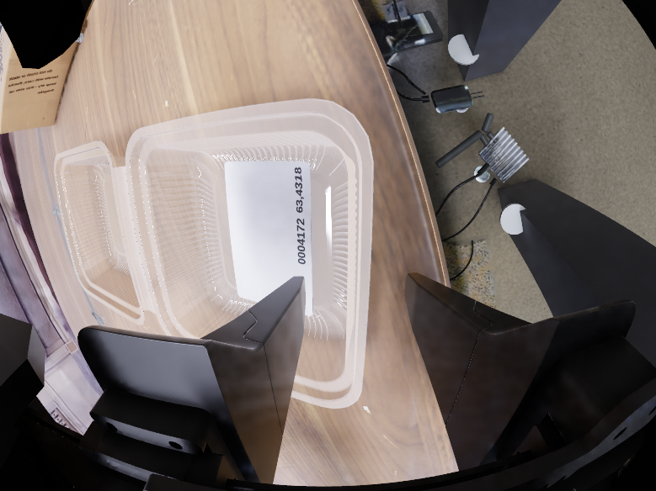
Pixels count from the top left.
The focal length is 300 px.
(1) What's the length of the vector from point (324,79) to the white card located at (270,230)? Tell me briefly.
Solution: Estimated: 8.4 cm.
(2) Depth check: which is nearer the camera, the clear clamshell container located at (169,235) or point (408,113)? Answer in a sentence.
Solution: It's the clear clamshell container located at (169,235).
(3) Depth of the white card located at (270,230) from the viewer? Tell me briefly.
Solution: Looks like 16.0 cm.
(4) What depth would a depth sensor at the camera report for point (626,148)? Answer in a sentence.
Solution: I'd say 60.4 cm.
